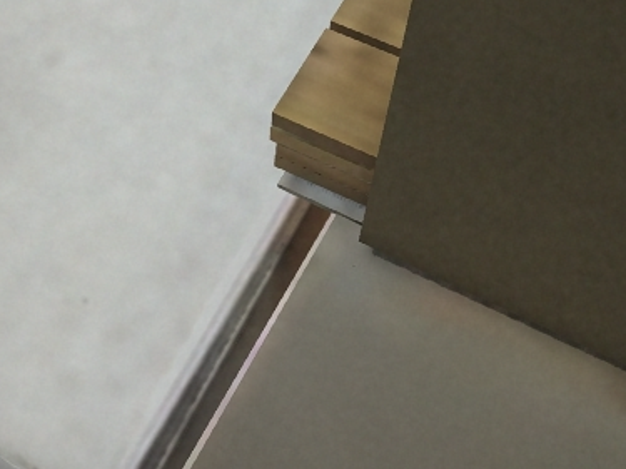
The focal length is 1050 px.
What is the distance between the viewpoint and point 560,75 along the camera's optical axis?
0.647 feet

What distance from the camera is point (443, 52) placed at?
205mm

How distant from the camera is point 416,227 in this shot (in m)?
0.26

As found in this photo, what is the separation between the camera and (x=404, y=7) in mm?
285

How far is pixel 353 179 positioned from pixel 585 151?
0.07 metres

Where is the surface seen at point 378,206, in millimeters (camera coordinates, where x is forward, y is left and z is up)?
(259, -15, 7)

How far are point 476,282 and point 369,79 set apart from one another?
0.189ft

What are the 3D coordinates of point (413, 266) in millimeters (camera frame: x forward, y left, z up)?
(275, -25, -8)

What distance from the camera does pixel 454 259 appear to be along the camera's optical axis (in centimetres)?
26.3

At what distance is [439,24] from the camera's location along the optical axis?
0.653ft

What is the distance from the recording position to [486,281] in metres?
0.27

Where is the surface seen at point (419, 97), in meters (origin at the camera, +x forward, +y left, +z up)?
(0.219, -0.021, 0.028)

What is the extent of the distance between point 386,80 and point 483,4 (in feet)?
0.28

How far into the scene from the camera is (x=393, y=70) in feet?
0.90

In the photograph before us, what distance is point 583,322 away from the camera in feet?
0.85

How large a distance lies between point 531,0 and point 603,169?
43 millimetres
